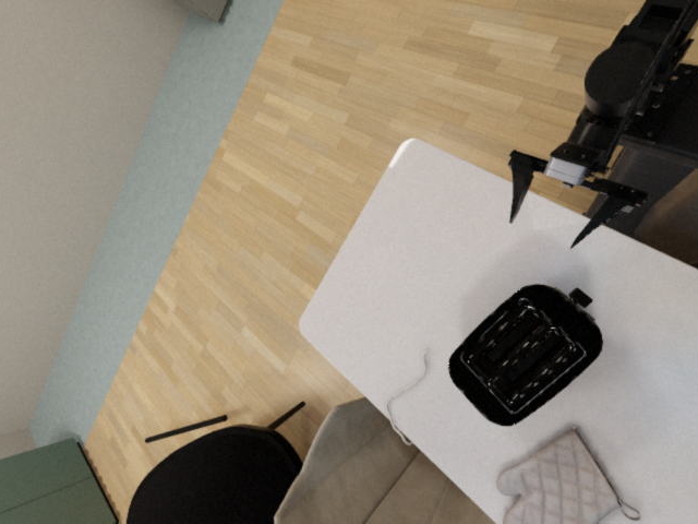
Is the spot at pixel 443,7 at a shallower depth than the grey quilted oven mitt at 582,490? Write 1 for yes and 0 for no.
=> 0
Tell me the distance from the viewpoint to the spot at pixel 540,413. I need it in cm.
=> The spot at pixel 540,413 lies at roughly 75.3 cm from the camera.
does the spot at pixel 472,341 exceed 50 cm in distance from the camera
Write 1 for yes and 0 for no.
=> 1
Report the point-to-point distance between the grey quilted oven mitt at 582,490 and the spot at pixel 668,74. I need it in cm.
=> The spot at pixel 668,74 lies at a distance from the grey quilted oven mitt at 582,490 of about 75.0 cm.
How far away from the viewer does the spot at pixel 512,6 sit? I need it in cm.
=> In camera coordinates, the spot at pixel 512,6 has a depth of 156.9 cm.
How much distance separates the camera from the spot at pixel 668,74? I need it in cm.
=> The distance between the lens and the spot at pixel 668,74 is 38.1 cm.
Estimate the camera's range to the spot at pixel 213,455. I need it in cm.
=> From the lens, the spot at pixel 213,455 is about 166.3 cm away.
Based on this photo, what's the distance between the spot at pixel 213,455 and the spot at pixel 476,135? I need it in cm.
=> Measured in 3D, the distance from the spot at pixel 213,455 to the spot at pixel 476,135 is 197.5 cm.
